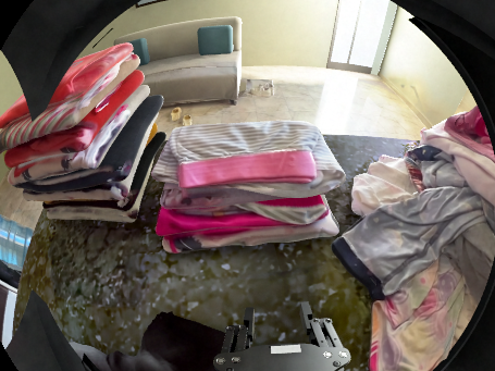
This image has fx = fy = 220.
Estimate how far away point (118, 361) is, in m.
0.150
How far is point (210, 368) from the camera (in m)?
0.166
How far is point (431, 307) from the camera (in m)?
0.199
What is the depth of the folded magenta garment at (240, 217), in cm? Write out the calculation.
Real size ≈ 2.8 cm
Edge pixels: (239, 203), (241, 227)
Size in the image = √((241 − 239)² + (227 − 203)²) = 24 px
Distance from the camera = focal length × real size / size in the image = 220 × 2.8 / 24 = 25.7 cm
